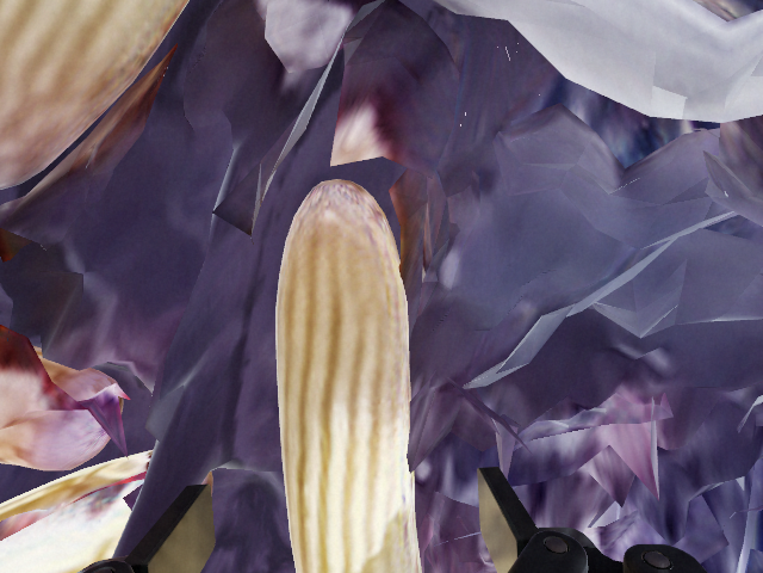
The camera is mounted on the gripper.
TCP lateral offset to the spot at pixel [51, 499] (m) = left 0.12
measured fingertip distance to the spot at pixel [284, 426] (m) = 0.03
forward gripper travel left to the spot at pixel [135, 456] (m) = 0.04
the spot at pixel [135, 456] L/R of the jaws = left
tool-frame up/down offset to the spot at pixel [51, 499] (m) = down 0.02
